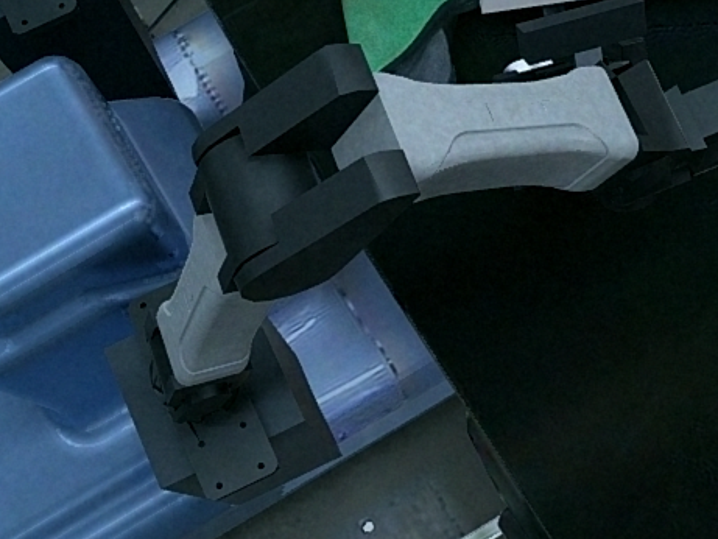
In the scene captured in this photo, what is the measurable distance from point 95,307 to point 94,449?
13.01 inches

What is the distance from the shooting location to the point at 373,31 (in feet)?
3.103

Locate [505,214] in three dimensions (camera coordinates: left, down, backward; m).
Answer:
(-0.135, -0.051, -0.917)

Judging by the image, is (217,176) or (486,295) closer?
(217,176)

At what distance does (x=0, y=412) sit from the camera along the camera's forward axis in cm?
127.0

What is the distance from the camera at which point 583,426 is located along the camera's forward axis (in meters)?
0.859

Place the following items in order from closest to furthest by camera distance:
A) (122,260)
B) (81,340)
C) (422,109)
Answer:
(422,109)
(122,260)
(81,340)

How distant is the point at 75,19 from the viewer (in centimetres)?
106.9

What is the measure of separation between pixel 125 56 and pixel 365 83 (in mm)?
726

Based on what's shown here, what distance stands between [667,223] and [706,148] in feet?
0.773

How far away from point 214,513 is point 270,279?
0.774 meters

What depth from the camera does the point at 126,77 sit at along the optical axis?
1.206 metres

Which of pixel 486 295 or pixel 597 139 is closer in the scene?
pixel 597 139

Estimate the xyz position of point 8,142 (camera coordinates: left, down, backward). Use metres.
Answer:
(0.326, -0.118, -0.943)

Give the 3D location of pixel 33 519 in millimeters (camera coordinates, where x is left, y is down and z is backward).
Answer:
(401, 309, -1229)

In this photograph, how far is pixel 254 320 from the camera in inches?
26.73

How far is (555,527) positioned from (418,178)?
441 mm

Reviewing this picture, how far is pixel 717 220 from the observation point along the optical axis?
89.9 centimetres

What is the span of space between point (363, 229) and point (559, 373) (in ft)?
1.351

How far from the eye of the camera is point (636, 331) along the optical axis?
87.7 centimetres

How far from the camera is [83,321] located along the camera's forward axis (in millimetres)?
989

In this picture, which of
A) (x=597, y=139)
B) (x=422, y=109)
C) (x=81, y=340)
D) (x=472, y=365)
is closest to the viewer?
(x=422, y=109)
